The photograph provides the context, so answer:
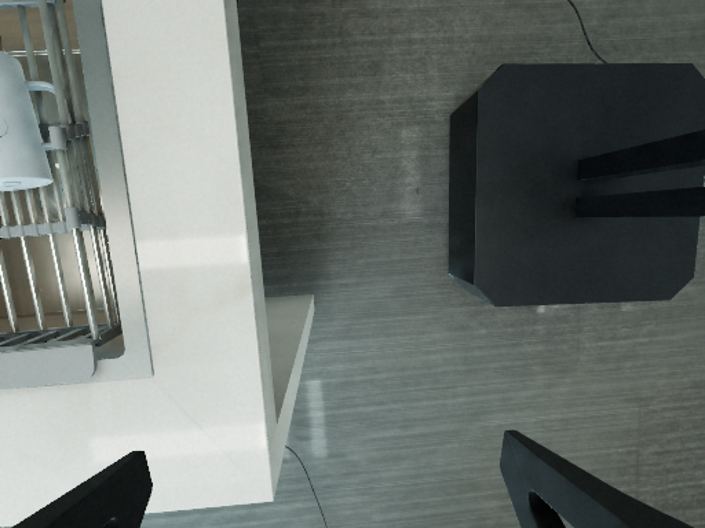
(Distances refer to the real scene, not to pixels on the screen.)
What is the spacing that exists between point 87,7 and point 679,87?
1216mm

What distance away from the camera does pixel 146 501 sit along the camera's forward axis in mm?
95

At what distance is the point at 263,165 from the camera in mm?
1092

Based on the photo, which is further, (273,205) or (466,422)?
(466,422)

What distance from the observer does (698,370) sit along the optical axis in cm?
125.9

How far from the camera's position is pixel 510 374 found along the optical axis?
4.014ft

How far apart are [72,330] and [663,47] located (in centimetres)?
166.0

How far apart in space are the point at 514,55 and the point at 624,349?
3.475 ft

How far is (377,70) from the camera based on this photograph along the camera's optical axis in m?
1.074

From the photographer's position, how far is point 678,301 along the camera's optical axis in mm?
1221

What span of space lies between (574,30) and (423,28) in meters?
0.474

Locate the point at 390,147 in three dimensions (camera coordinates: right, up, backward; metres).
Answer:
(0.119, 0.365, -1.105)

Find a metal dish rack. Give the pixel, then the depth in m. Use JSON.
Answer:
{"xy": [26, 365], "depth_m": 0.335}

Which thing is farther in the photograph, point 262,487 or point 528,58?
point 528,58

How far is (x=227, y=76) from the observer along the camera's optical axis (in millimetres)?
319

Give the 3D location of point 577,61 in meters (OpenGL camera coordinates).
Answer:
(0.704, 0.635, -1.101)

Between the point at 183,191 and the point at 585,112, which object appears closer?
the point at 183,191

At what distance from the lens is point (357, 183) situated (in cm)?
111.4
